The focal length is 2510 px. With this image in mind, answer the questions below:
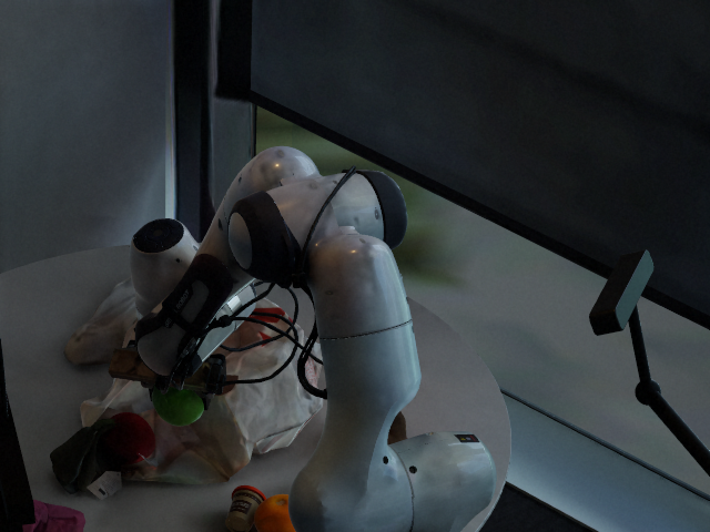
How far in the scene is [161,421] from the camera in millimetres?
3754

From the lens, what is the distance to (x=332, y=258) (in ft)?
9.412

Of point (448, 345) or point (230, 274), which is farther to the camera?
point (448, 345)

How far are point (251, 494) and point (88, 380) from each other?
0.421 m

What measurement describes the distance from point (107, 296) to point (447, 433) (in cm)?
121.4

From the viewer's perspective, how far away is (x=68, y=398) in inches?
149.65

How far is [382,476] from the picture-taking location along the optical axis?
2.870 metres

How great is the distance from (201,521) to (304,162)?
74.3cm

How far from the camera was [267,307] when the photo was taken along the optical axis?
146.60 inches

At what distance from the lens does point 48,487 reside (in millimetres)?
3618

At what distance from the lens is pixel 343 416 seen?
2.878m

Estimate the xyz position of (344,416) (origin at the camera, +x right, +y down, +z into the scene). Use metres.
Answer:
(-0.012, 0.172, 2.877)

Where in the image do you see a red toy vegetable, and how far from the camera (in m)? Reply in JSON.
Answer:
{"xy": [138, 439], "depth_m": 3.609}

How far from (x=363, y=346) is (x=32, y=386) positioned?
1.089 metres

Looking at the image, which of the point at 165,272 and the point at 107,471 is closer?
the point at 165,272

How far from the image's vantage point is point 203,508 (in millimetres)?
3592

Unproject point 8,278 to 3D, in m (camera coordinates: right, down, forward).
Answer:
(-0.562, 0.021, 4.070)

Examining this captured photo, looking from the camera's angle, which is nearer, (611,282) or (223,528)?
(611,282)
